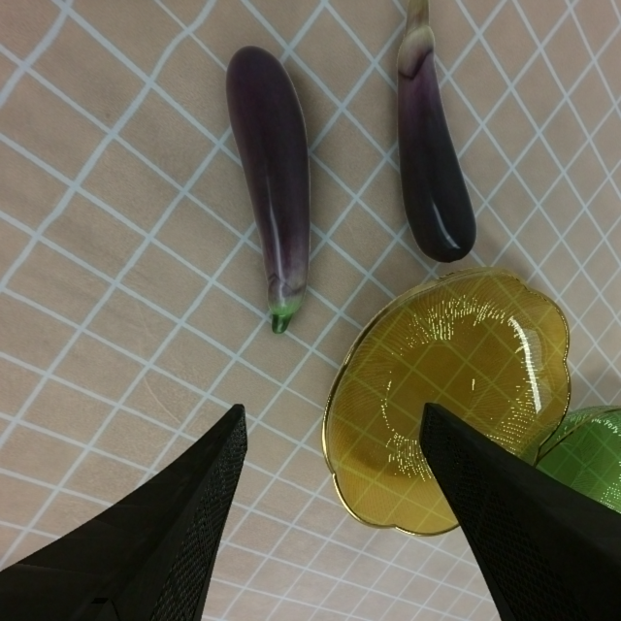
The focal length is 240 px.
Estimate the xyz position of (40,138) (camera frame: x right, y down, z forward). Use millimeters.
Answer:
(-159, -101, 139)

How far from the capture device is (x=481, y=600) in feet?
1.094

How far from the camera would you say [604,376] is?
301 mm

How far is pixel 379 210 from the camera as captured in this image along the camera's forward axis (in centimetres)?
19.3

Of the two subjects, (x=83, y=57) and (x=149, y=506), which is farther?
(x=83, y=57)

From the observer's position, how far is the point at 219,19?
0.482 feet

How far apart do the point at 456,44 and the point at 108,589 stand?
12.65 inches

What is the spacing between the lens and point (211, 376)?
0.188 metres

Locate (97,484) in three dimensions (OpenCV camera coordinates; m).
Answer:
(-0.166, 0.136, 0.184)

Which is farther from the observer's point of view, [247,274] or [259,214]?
[247,274]

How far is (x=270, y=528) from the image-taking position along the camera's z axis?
8.98 inches

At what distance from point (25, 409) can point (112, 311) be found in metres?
0.090

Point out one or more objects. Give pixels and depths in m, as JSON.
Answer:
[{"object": "purple eggplant", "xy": [266, 103], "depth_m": 0.123}]

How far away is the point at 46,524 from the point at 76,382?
0.119 m

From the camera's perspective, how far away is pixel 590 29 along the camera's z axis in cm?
20.5

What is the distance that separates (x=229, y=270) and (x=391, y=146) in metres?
0.159

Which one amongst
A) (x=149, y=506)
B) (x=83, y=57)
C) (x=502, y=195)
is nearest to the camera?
(x=149, y=506)

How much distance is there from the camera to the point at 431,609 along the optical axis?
311mm
